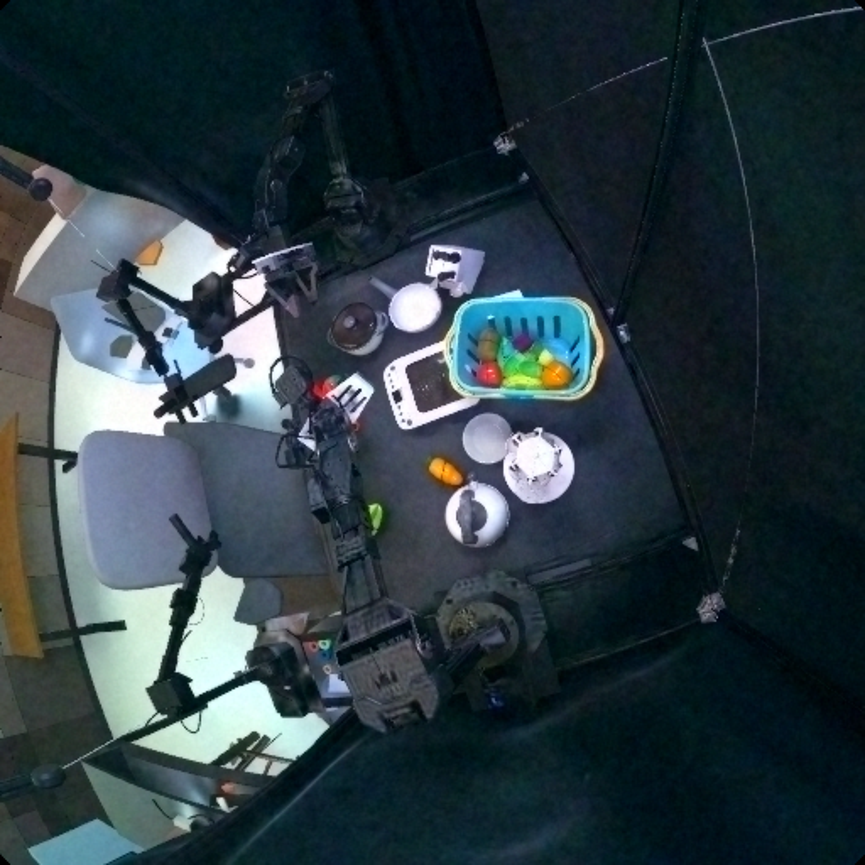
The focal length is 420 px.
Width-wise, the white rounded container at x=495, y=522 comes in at 4.7 in.
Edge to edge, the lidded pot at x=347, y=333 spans 4.5 in.
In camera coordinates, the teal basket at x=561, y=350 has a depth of 31.8 in.
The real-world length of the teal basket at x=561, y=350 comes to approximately 11.3 in.
